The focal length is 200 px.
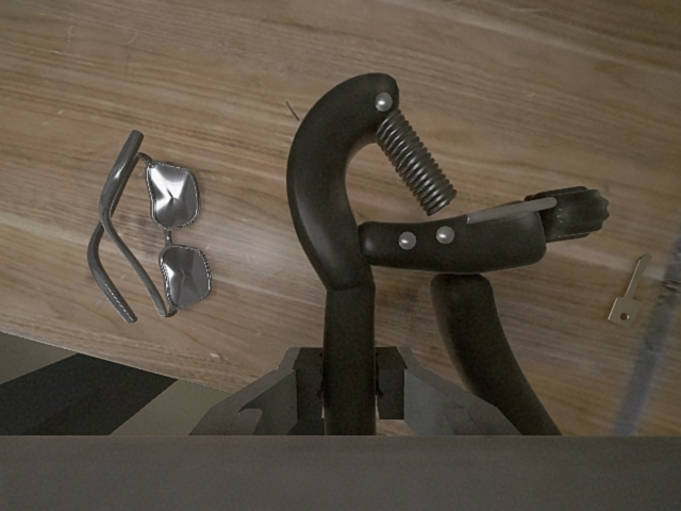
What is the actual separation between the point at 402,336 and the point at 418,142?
17.5cm

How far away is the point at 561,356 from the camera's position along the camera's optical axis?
0.191 metres

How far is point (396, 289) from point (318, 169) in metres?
0.153

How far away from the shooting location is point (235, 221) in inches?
7.49

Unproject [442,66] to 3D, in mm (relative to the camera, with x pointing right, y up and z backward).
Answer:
(91, 170, -180)

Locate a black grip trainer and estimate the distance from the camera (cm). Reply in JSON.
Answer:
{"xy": [325, 210], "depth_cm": 6.4}

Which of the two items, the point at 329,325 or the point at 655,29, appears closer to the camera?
the point at 329,325

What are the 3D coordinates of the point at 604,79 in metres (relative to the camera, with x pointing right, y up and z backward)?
(0.235, 0.157, -0.178)

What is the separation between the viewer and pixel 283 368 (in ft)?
0.219

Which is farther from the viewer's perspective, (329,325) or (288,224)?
(288,224)

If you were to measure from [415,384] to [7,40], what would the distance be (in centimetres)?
42.8

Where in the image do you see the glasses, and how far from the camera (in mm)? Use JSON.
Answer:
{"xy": [177, 197], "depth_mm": 186}

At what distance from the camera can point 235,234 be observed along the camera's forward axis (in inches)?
7.51

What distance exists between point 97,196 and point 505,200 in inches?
15.19

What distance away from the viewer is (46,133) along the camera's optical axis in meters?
0.190

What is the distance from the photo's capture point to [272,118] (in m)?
0.185

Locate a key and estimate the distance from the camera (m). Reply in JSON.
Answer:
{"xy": [618, 303], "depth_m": 0.184}

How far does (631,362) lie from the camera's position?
19.0 centimetres

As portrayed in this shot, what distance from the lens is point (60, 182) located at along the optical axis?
0.192 meters
